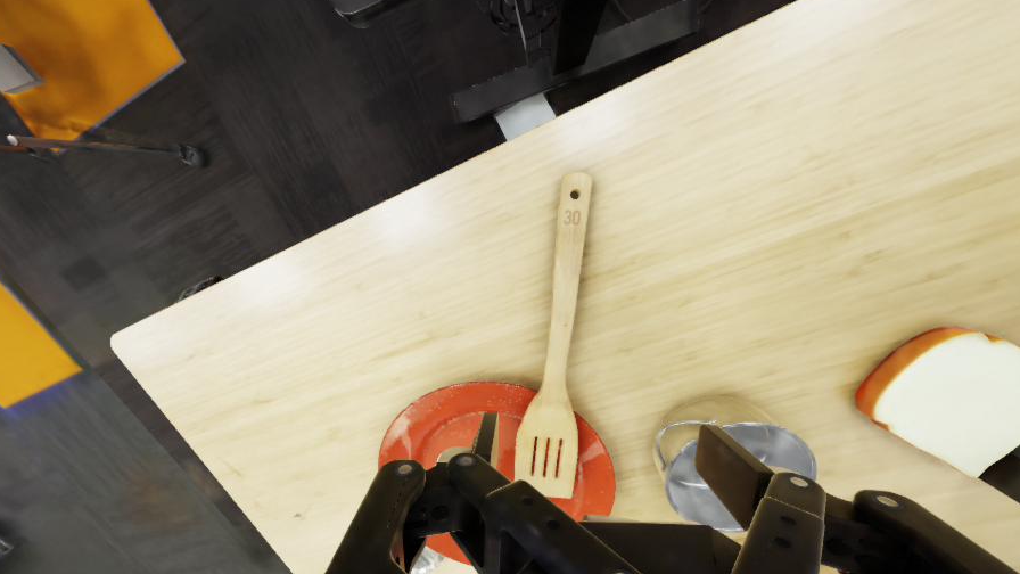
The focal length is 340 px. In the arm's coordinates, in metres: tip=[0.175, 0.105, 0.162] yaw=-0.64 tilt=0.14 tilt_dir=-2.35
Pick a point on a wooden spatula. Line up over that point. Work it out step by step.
Wooden spatula: at (544, 424)
Going straight down, the gripper lands at: (565, 327)
Error right in the image ≈ -0.014 m
Error up in the image ≈ -0.094 m
Image right, in the arm's axes = (cos(yaw), sin(yaw)) = (cos(-0.64), sin(-0.64)) = (0.802, -0.597)
Image up, in the arm's axes = (-sin(yaw), cos(yaw)) = (0.597, 0.802)
Move = error right * image right + error up * image up = -0.014 * (0.802, -0.597) + (-0.094) * (0.597, 0.802) = (-0.067, -0.067) m
New position = tip + move = (0.175, 0.105) + (-0.067, -0.067) = (0.108, 0.038) m
Length of the move = sqrt((-0.067)^2 + (-0.067)^2) = 0.095 m
Lined up already (within 0.02 m)? 0.095 >= 0.02, so no
